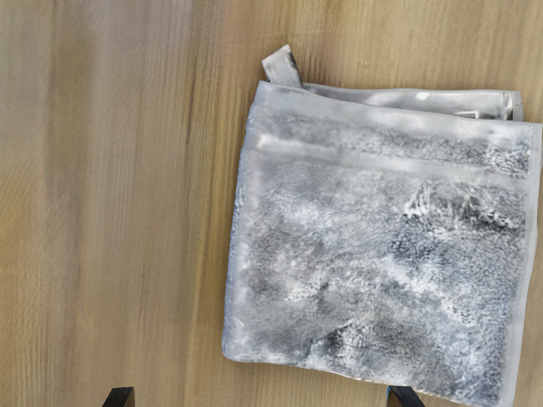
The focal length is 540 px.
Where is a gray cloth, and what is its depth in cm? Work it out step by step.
Location: (442, 203)
Opposite edges: (235, 197), (535, 255)
Apparent size = √((535 − 235)² + (255 − 197)²) = 306 px
Real size ≈ 17.2 cm
Distance from the camera = focal length × real size / apparent size = 540 × 17.2 / 306 = 30.4 cm
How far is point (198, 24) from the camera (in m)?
0.341
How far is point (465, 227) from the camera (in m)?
0.302
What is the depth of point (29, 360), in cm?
38.8
